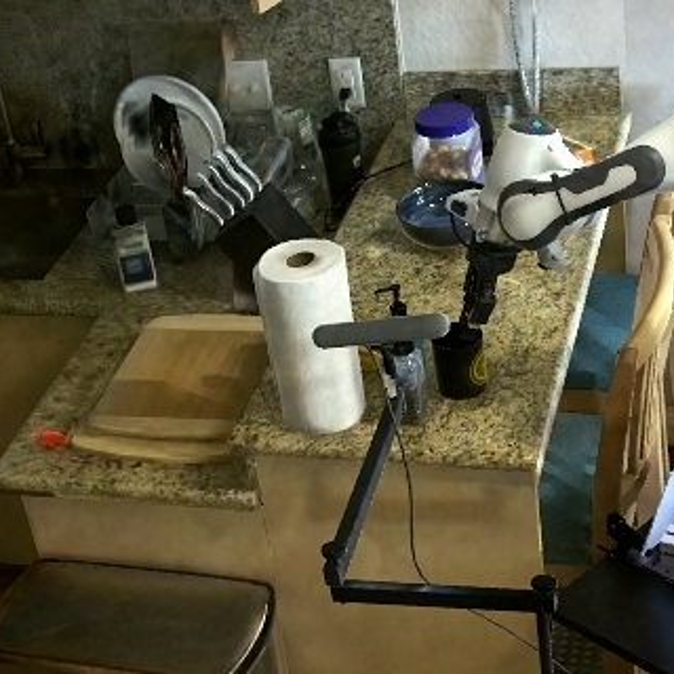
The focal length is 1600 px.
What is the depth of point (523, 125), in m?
2.30
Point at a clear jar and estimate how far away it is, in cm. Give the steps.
Position in the image: (466, 154)
Endpoints: (412, 158), (482, 152)
Apparent size = √((482 - 412)² + (158 - 152)²) = 70 px
True size ≈ 13.7 cm
Distance from the camera = focal length · true size / apparent size = 1600 · 13.7 / 70 = 313.1 cm
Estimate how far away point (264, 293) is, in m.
2.45
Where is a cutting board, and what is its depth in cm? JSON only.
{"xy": [142, 451], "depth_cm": 275.0}
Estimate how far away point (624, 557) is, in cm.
251.4
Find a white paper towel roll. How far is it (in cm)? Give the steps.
Position in the image: (302, 371)
Endpoints: (295, 240), (322, 433)
Apparent size = √((322 - 295)² + (433 - 240)²) = 195 px
True size ≈ 30.9 cm
Distance from the camera = focal length · true size / apparent size = 1600 · 30.9 / 195 = 253.5 cm
